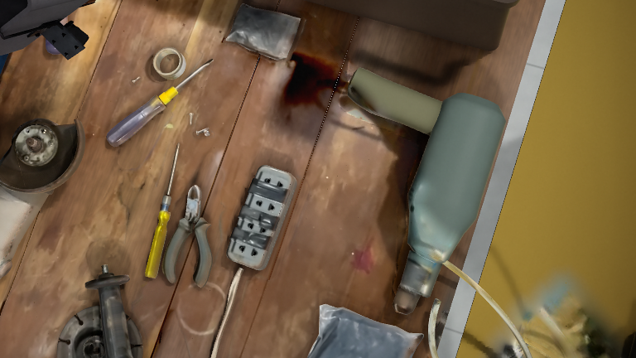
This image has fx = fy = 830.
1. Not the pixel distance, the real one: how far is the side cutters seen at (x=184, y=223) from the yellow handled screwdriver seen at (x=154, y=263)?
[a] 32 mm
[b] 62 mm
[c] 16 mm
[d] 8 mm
[b] 62 mm
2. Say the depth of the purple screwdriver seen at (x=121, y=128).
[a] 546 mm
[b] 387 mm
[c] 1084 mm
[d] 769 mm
[c] 1084 mm
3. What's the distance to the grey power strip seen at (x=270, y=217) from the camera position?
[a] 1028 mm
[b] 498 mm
[a] 1028 mm
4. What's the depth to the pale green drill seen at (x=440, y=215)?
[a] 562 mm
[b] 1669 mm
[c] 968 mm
[c] 968 mm
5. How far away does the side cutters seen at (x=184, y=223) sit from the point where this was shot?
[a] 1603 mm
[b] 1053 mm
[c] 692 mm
[b] 1053 mm
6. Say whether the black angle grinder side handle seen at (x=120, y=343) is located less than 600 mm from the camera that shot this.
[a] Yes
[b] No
[b] No
